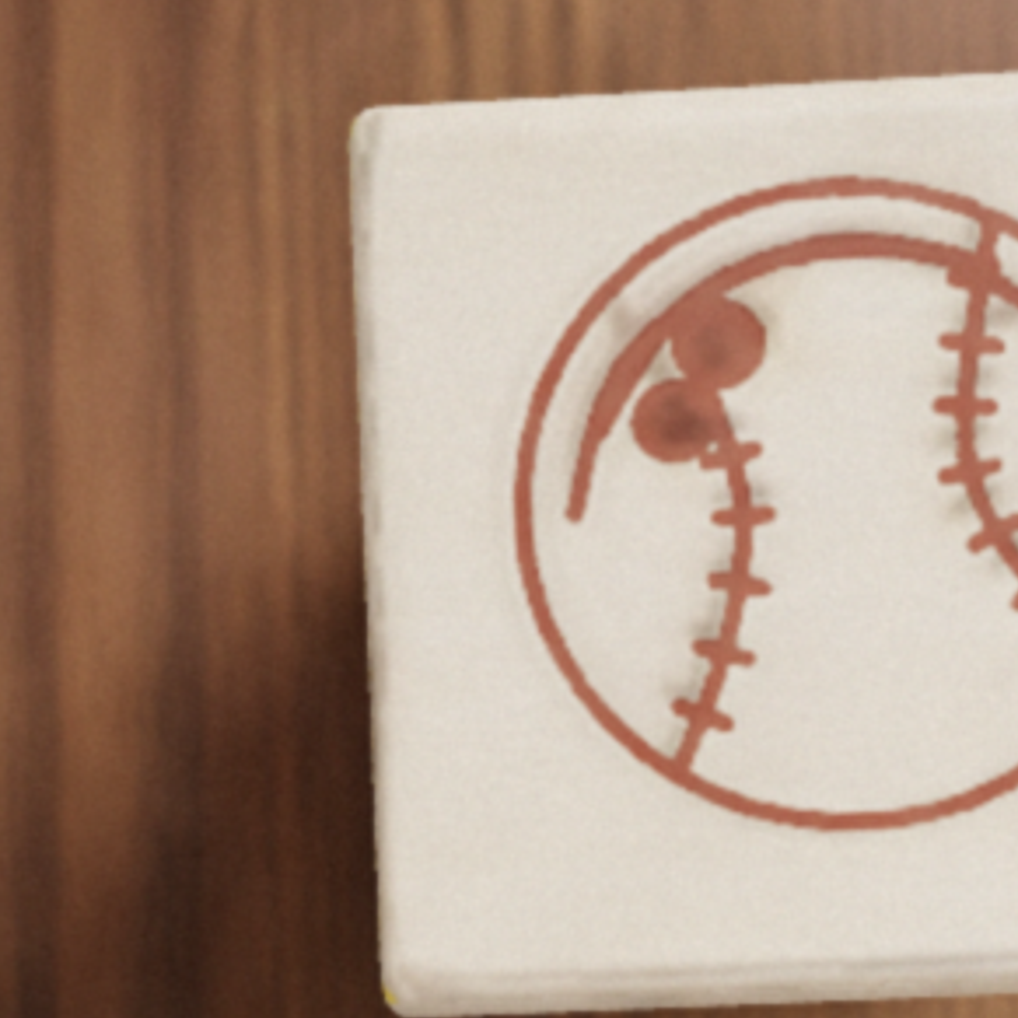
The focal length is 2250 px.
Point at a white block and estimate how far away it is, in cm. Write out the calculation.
Position in the image: (673, 634)
Edge pixels: (814, 84), (864, 1000)
Size in pixels = √((864 − 814)² + (1000 − 84)²) = 917 px
Actual size ≈ 2.9 cm
Depth = focal length × actual size / size in pixels = 2250 × 2.9 / 917 = 7.1 cm
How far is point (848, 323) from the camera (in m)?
0.071
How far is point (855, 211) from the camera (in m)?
0.071
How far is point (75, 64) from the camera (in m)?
0.134
